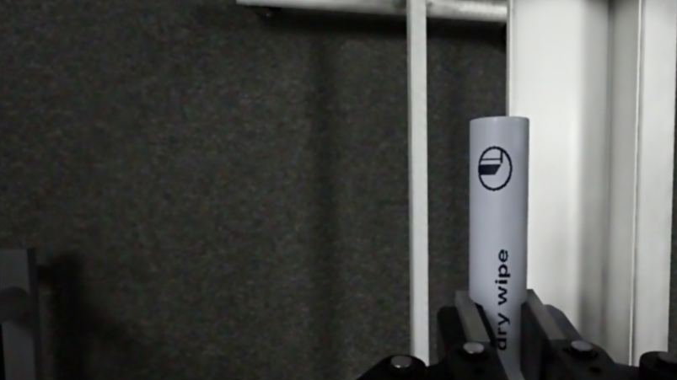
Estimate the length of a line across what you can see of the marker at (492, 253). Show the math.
True size ≈ 1.8 cm
Endpoints: (469, 253), (527, 254)
Size in the image = √((527 - 469)² + (254 - 253)²) = 58 px
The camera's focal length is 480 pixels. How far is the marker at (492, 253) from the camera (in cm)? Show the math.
Depth = focal length · true size / size in the image = 480 · 1.8 / 58 = 14.9 cm
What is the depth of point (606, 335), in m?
0.305
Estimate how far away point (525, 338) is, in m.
0.147
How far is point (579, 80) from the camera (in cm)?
29.3
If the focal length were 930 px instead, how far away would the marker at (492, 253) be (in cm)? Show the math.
Depth = focal length · true size / size in the image = 930 · 1.8 / 58 = 28.9 cm
